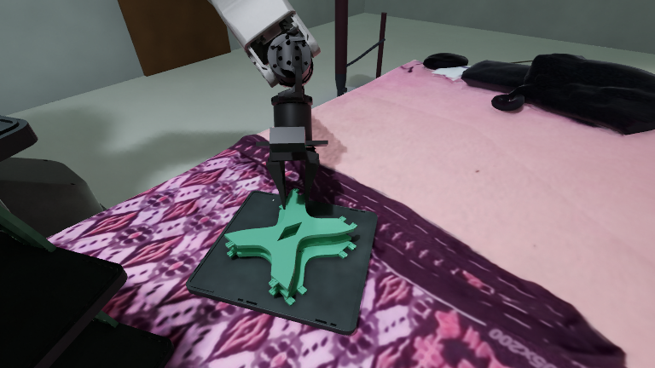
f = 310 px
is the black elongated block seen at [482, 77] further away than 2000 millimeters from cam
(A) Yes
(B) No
(B) No

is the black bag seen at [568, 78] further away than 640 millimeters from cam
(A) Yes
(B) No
(A) Yes

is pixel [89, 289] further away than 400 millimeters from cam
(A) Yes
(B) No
(B) No

